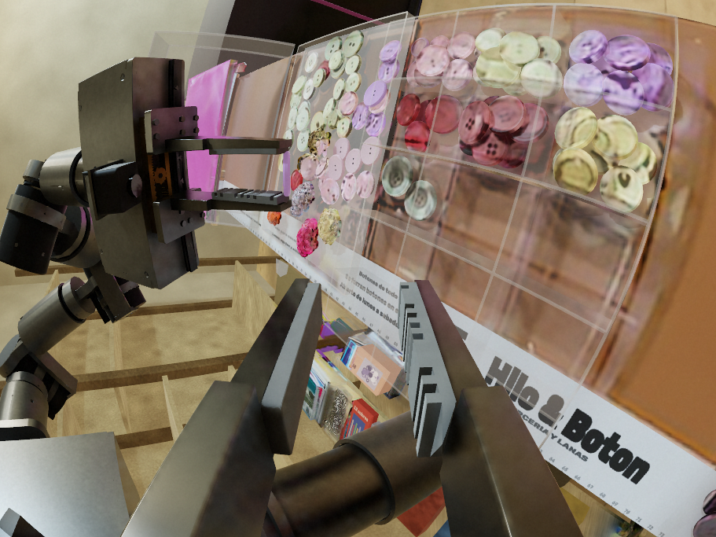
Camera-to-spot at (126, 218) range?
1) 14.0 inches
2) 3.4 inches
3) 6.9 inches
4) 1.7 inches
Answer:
3
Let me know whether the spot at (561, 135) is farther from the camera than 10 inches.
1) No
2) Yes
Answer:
1
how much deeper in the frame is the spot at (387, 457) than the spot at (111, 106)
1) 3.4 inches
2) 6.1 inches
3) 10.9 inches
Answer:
3
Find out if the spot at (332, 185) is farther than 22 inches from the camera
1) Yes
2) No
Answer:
2
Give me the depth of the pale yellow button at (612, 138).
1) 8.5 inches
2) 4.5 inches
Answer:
2
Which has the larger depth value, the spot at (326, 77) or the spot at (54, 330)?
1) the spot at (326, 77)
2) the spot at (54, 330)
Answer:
2
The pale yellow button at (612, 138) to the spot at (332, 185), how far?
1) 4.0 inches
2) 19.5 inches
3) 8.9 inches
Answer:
3
